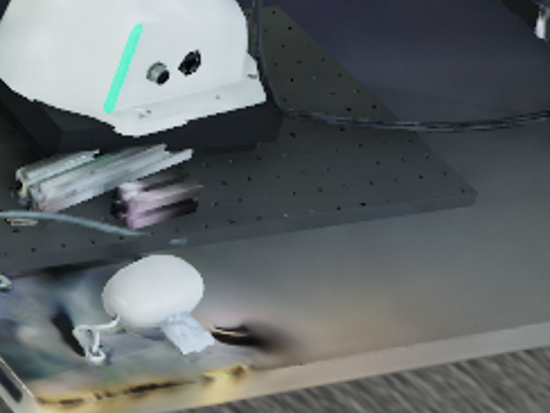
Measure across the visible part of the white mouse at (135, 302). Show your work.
Physical size ~ 4.8 cm
Opposite edges: (118, 270), (149, 327)
Size in pixels = sqrt((149 - 118)**2 + (327 - 270)**2) = 65 px
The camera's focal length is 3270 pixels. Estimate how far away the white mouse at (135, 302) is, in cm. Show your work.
Distance = focal length * physical size / size in pixels = 3270 * 4.8 / 65 = 241.5 cm
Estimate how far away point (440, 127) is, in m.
2.68
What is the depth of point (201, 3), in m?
2.49
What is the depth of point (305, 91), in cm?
269.8
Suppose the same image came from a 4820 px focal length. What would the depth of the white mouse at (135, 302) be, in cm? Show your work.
Distance = focal length * physical size / size in pixels = 4820 * 4.8 / 65 = 355.9 cm
